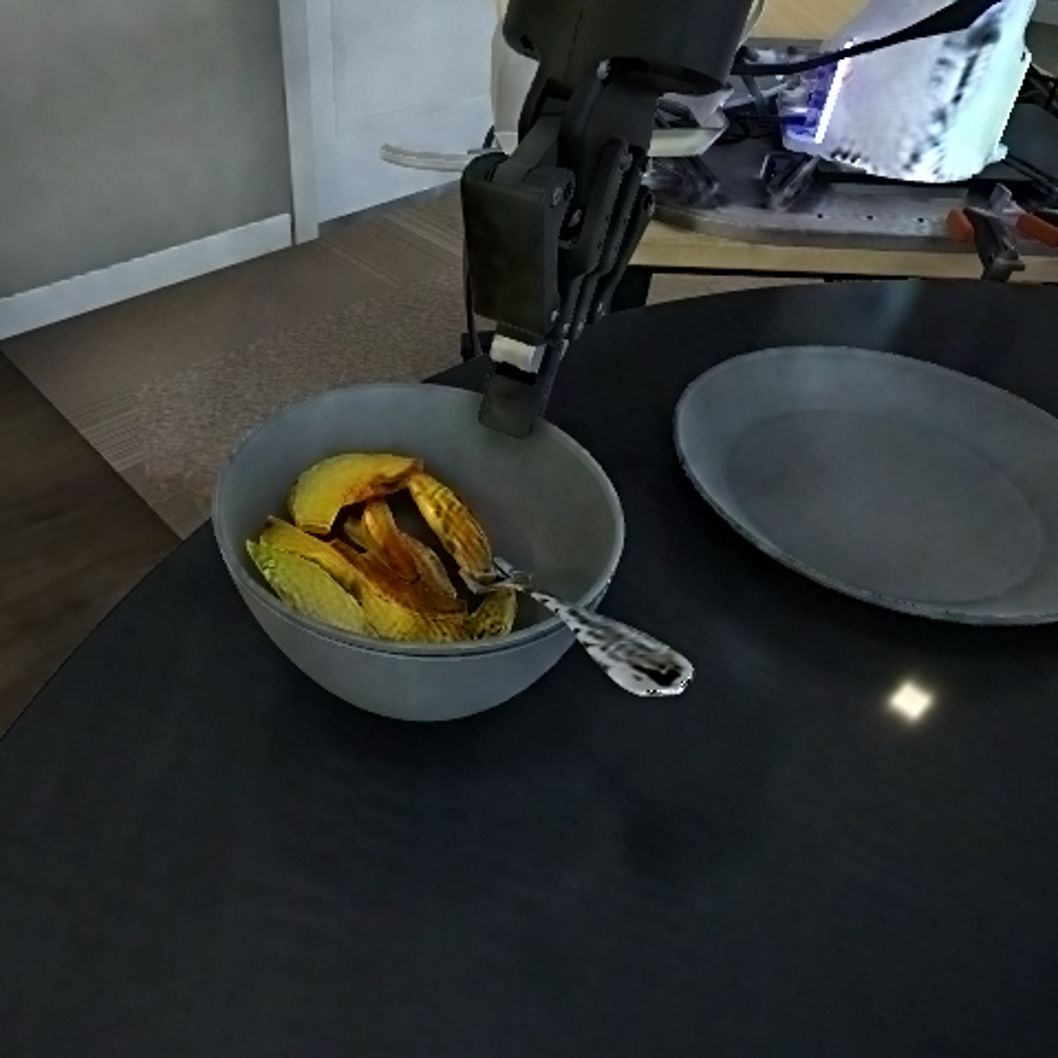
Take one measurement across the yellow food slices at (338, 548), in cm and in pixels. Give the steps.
True span ≈ 8.8 cm
Endpoints: (246, 548), (488, 548)
Apparent span = 488 - 246 = 242 px
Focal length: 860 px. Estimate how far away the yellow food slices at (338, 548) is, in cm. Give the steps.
Depth = focal length · true span / apparent span = 860 · 8.8 / 242 = 31.3 cm
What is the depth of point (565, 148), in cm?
26.1
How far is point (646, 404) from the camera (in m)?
0.47
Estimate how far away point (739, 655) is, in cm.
34.5
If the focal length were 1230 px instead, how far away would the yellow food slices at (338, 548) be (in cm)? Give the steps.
Depth = focal length · true span / apparent span = 1230 · 8.8 / 242 = 44.7 cm
